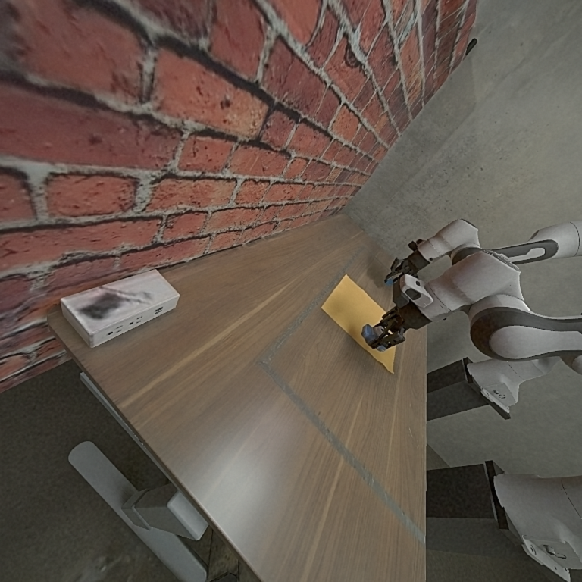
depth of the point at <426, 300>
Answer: 0.501 m
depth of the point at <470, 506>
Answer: 0.623 m
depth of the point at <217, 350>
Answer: 0.438 m
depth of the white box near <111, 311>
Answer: 0.336 m
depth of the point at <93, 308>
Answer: 0.325 m
